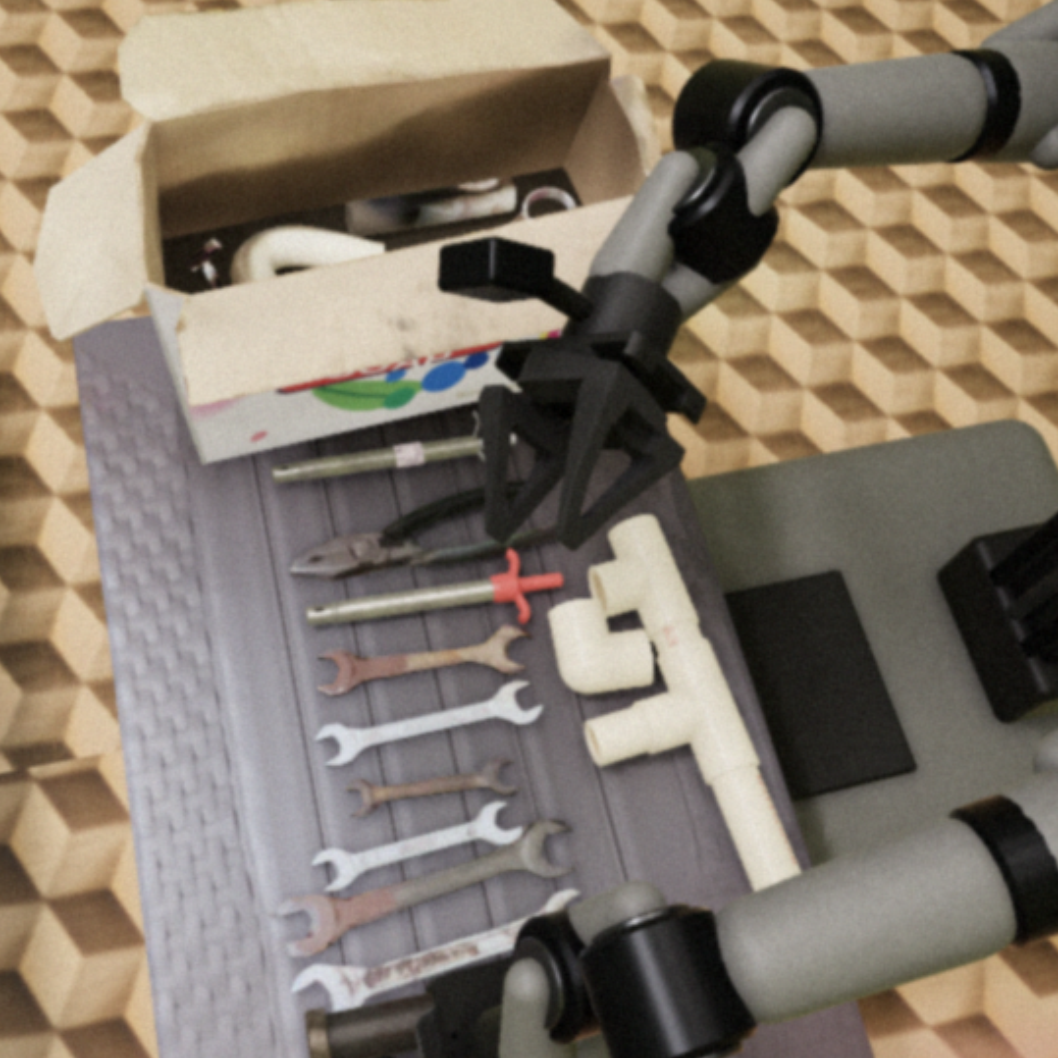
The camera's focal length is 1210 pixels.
- the cream elbow fitting at [609, 656] real width: 6.4 cm.
- distance from the small brown spanner at [468, 780] to the dark handled pliers at [379, 550]: 17.4 cm.
- the large rusty silver spanner at [342, 982] depth from viewpoint: 73.6 cm.
